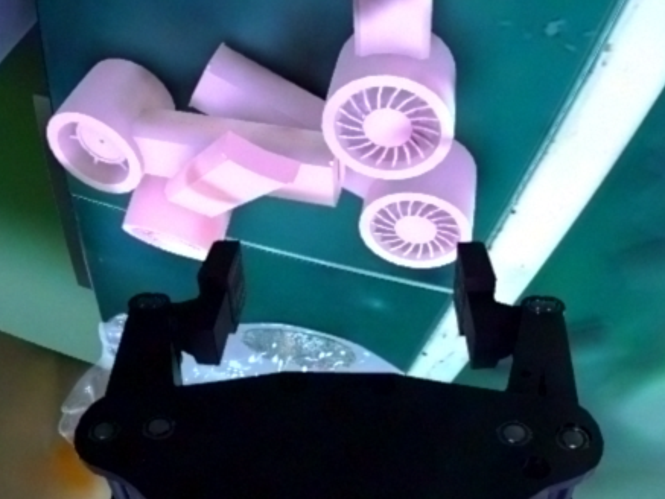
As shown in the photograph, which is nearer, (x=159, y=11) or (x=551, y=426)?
(x=551, y=426)

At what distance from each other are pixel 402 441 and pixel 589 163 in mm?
282

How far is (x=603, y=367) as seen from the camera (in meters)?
0.523

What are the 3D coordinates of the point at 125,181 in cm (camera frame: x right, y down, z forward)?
(-11.6, -3.5, 33.7)

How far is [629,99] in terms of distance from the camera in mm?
295

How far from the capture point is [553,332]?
12.7cm

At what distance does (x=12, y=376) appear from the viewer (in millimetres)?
666

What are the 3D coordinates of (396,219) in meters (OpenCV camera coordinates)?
(0.034, -0.015, 0.328)

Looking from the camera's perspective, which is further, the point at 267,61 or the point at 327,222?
the point at 327,222

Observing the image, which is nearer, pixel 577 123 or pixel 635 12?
pixel 635 12

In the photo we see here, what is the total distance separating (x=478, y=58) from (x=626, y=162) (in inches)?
4.54

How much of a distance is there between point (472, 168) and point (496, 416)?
252 millimetres

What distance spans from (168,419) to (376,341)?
0.431 m

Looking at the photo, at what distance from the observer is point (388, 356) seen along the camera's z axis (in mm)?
548

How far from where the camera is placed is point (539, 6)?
10.34 inches

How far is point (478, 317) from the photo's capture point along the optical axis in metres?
0.139

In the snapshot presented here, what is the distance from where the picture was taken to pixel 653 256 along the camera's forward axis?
1.293 feet
